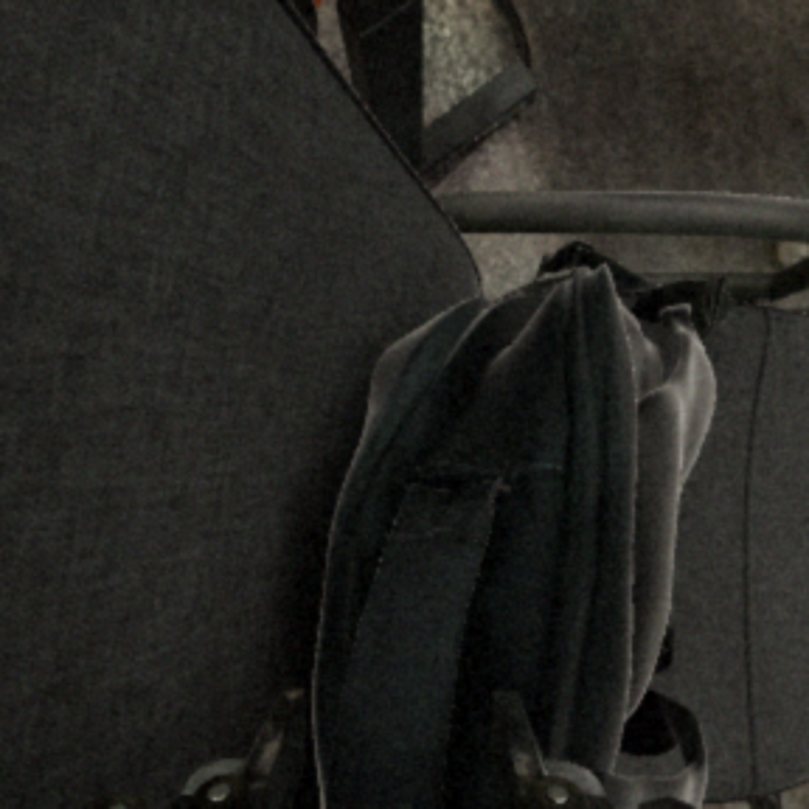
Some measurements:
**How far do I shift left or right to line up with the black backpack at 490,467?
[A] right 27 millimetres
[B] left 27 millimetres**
[A]

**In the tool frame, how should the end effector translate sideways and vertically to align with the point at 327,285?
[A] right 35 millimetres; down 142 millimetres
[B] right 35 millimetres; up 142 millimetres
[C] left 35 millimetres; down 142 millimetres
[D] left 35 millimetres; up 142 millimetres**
[D]

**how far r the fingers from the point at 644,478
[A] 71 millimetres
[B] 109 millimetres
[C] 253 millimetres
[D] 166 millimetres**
[B]

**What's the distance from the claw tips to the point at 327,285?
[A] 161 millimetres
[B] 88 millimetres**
[A]

